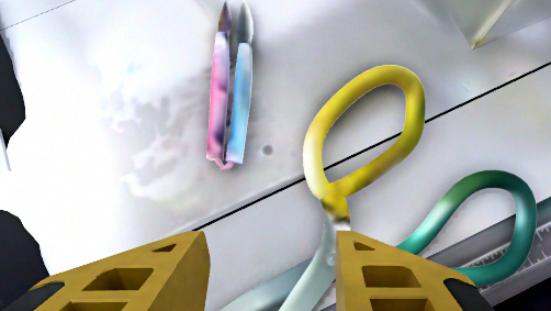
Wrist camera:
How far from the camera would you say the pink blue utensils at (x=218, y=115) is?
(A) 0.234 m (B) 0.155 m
(A) 0.234 m
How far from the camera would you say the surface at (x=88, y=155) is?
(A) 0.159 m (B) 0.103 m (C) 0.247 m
(C) 0.247 m
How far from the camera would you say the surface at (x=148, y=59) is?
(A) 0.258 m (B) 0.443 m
(A) 0.258 m
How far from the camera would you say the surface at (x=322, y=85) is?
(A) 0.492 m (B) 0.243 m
(B) 0.243 m
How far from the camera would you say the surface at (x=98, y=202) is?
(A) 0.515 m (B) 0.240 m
(B) 0.240 m
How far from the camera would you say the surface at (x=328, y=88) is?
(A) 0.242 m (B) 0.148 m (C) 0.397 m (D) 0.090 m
(A) 0.242 m
